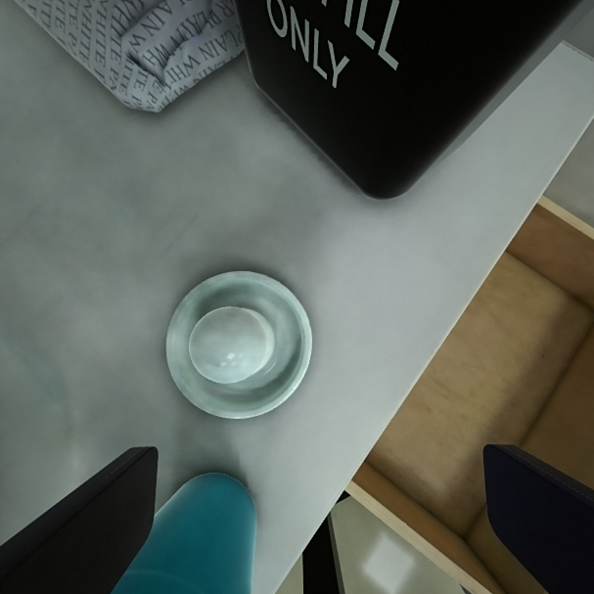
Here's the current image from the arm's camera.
Calculate the distance from the round white kitchenware at <211, 359> to the surface at <369, 281>. About 13.0 cm, straight-line.
How far back is the surface at <29, 217> relative to the round white kitchenware at <211, 359>, as seen by the camera? Just about 7.9 cm.
For this image, determine the depth of the surface at <523, 124>. Somewhere near 21.1 cm.
How far does the surface at <287, 113> lie from the point of view of this shot? The depth is 18.9 cm.
